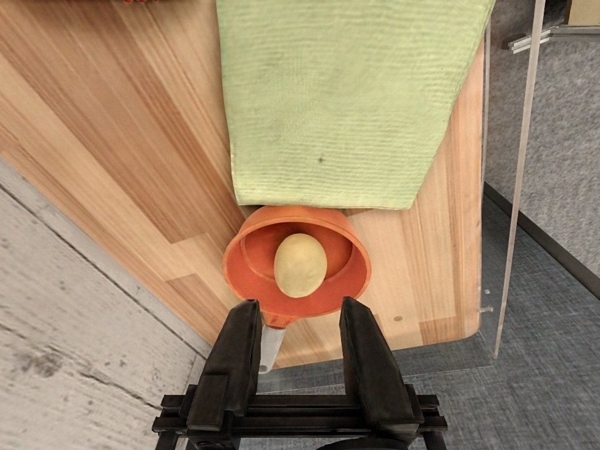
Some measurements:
viewer distance to the yellow potato at column 292, row 259 (cm): 14
viewer distance to point column 82, row 123 (cm): 13
viewer distance to point column 462, row 88 (cm): 12
viewer distance to point column 542, row 67 (cm): 61
viewer distance to point column 330, row 147 (cm): 12
viewer distance to point column 70, row 203 (cm): 16
sensor-to-point column 89, row 120 distance (cm): 13
